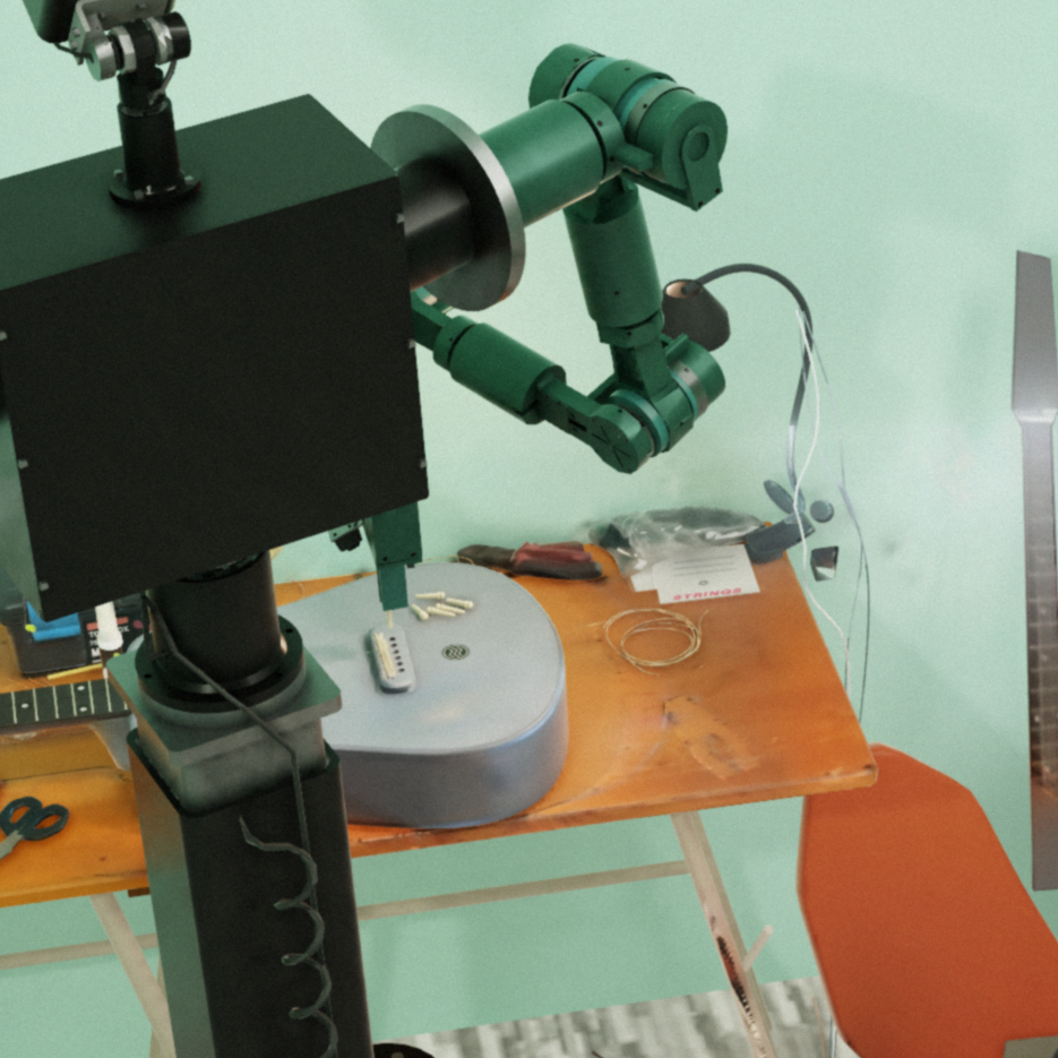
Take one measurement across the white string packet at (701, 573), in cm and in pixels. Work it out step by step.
True span ≈ 12.4 cm
Edge pixels: (632, 582), (751, 568)
Apparent span = √((751 − 632)² + (582 − 568)²) = 120 px
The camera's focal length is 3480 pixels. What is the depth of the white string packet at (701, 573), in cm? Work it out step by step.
Depth = focal length × true span / apparent span = 3480 × 12.4 / 120 = 359.6 cm
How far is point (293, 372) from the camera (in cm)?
258.8
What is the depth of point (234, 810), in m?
2.776
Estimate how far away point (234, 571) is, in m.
2.695
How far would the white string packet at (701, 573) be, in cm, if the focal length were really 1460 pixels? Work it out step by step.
Depth = focal length × true span / apparent span = 1460 × 12.4 / 120 = 150.9 cm
